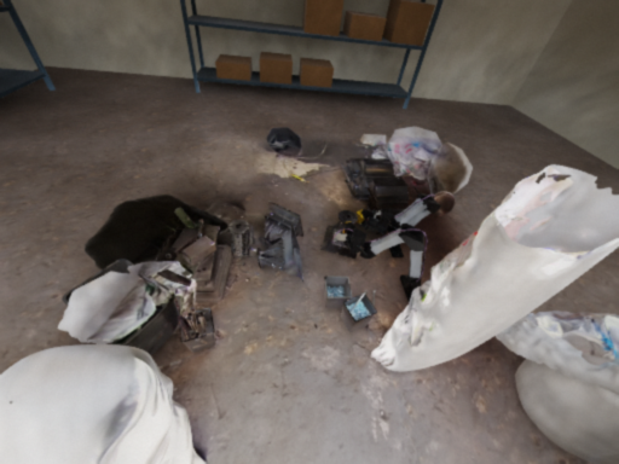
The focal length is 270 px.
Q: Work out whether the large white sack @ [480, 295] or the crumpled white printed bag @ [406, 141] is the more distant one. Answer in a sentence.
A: The crumpled white printed bag is deeper.
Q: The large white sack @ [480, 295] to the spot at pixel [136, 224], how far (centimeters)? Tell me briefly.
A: 152 centimeters or so.
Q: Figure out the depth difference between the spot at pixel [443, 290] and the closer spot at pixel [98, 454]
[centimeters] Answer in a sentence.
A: The spot at pixel [443, 290] is 37 centimeters farther back.
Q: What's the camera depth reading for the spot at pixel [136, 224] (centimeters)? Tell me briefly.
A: Somewhere near 139 centimeters.
